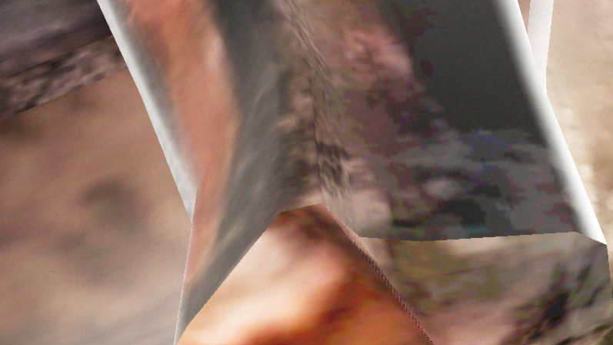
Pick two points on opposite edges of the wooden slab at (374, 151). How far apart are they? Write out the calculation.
Actual span ~ 8.1 cm
Endpoints: (177, 186), (556, 119)
Span in the image = sqrt((556 - 177)**2 + (186 - 119)**2) = 385 px
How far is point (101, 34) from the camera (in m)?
0.47
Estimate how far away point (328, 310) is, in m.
0.33
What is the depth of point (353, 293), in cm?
32.6
